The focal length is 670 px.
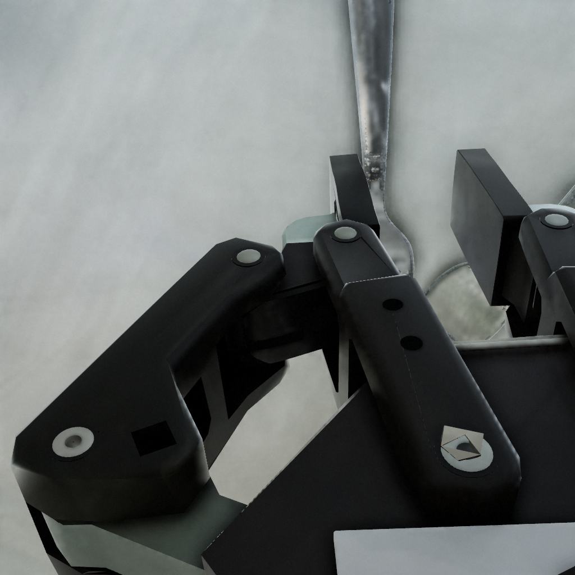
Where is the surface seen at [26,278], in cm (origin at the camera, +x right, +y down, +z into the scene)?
(-8.0, -0.3, 20.7)

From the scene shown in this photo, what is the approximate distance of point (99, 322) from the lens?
0.714 ft

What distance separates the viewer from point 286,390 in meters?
0.23

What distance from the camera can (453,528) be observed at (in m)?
0.07

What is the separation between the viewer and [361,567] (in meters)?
0.07

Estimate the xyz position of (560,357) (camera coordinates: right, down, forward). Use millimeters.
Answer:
(39, 10, 97)

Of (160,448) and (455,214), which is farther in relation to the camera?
(455,214)

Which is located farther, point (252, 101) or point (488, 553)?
point (252, 101)

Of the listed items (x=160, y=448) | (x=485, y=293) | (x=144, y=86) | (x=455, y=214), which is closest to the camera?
(x=160, y=448)

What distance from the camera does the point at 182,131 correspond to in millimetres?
208

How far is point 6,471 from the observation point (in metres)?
0.22

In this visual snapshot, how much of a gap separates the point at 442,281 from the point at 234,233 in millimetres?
69

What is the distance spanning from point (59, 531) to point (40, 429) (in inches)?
0.51

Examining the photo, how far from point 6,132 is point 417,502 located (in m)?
0.16

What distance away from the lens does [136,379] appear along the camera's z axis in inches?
3.64

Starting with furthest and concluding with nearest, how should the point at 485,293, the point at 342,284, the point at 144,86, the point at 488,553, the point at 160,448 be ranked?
the point at 144,86 → the point at 485,293 → the point at 342,284 → the point at 160,448 → the point at 488,553

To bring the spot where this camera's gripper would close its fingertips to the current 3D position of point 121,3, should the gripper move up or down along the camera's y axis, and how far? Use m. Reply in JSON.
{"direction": "up", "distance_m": 0.055}

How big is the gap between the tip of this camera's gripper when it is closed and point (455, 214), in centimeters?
1.4

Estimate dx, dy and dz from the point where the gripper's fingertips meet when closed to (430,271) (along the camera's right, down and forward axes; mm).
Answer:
(17, 20, 51)

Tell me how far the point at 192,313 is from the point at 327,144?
0.392 ft

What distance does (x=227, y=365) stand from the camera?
0.422 feet

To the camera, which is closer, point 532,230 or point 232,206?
point 532,230

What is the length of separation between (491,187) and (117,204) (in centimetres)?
11.7

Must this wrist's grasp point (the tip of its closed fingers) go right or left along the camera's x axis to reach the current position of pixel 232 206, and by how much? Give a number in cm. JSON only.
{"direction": "left", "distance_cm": 4.7}

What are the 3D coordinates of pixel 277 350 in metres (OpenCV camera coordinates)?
(-0.002, 0.011, 0.122)

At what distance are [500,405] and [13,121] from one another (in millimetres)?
153

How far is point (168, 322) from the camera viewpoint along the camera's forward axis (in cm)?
10.4
